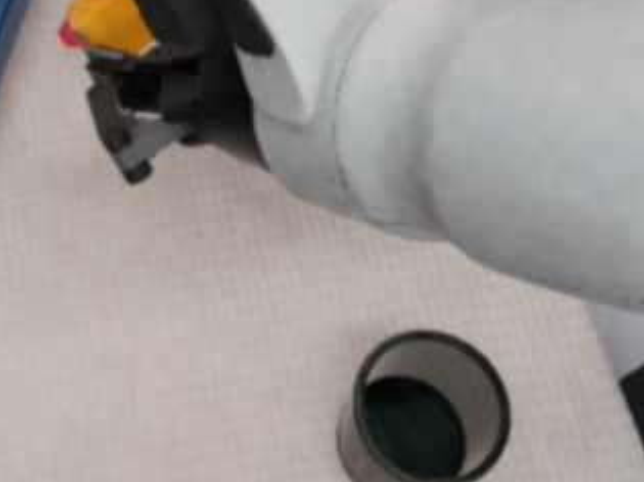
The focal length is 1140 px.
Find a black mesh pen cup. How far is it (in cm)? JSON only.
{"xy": [420, 380], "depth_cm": 72.9}
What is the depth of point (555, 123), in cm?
28.5
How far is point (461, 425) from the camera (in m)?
0.718
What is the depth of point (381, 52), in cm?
34.6
